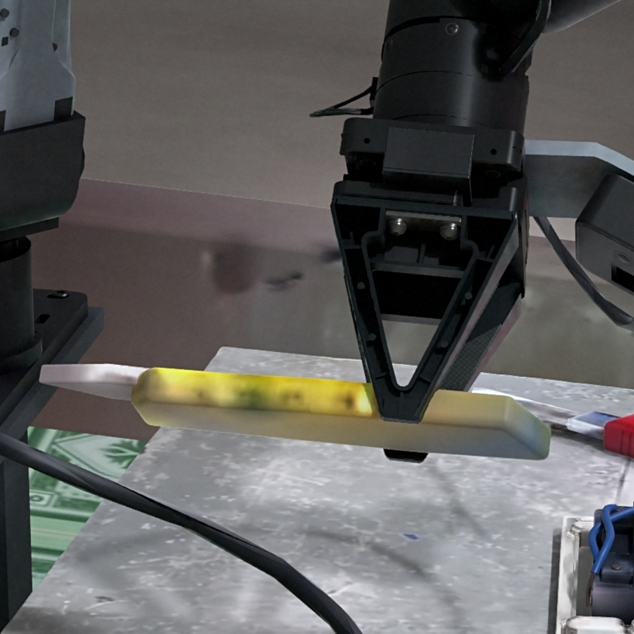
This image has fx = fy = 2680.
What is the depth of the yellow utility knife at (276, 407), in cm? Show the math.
Real size ≈ 16.9 cm
Edges: (87, 393), (551, 429)
Apparent size = √((551 - 87)² + (429 - 393)²) = 465 px
Distance = focal length · real size / apparent size = 2680 · 16.9 / 465 = 97.4 cm
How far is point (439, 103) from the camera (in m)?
0.977
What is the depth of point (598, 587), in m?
1.090
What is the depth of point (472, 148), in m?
0.942
